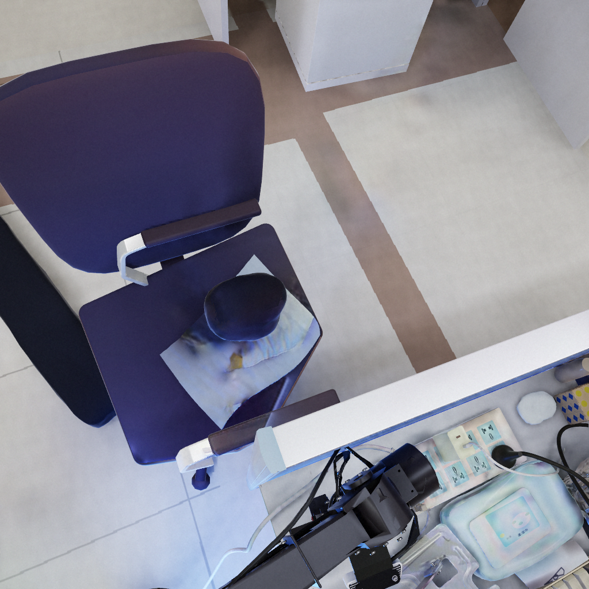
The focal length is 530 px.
farther object (the point at (244, 71) | the point at (134, 219)): The point at (134, 219).
camera range to the cylinder at (571, 374): 0.90 meters.
the point at (7, 303) camera distance: 1.54 meters.
spatial distance the point at (134, 219) to the cylinder at (571, 374): 0.85 meters.
line length the point at (194, 229) to the point at (50, 557): 1.02 meters.
